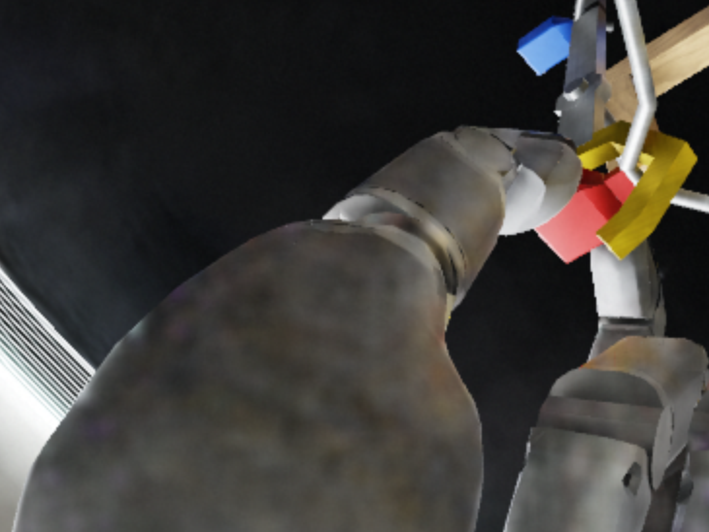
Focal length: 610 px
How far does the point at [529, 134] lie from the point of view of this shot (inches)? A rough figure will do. The camera is 4 inches from the point at [529, 134].
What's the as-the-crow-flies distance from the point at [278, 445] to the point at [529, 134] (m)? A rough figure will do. 0.09 metres
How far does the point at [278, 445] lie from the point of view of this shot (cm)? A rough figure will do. Depth: 5 centimetres.
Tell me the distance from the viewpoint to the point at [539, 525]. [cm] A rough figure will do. It's roughly 6 centimetres from the lens.
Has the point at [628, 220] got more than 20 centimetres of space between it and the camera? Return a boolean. False
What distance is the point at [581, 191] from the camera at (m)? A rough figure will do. Roughly 0.12 metres from the viewpoint.
